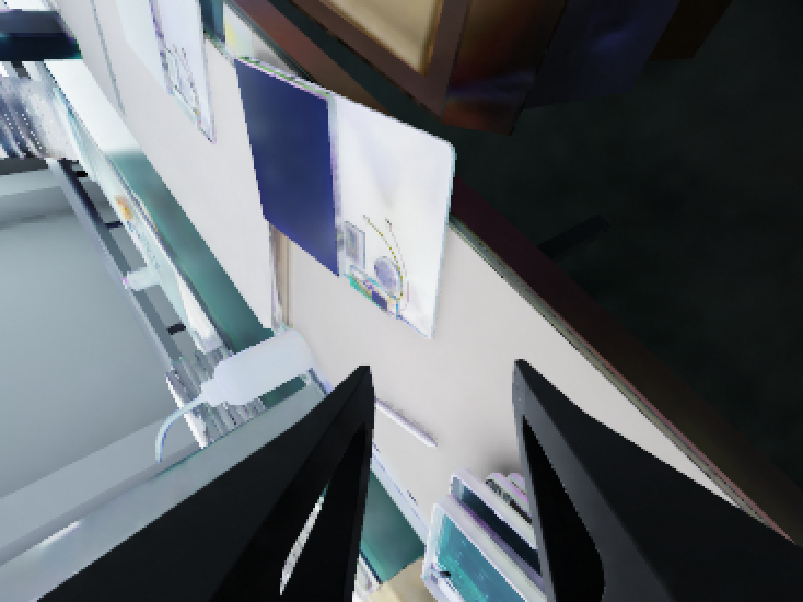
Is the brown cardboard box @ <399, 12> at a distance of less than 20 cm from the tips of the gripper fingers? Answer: no
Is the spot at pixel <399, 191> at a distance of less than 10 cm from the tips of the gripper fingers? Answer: no
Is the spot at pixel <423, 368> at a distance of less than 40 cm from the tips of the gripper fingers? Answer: yes
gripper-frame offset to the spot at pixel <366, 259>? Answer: 6.0 cm to the left, then 6.8 cm down, then 21.8 cm forward
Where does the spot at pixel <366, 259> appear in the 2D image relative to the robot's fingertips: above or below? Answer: above
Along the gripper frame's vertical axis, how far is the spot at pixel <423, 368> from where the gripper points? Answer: 15.2 cm down
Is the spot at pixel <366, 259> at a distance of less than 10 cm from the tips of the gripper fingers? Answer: no
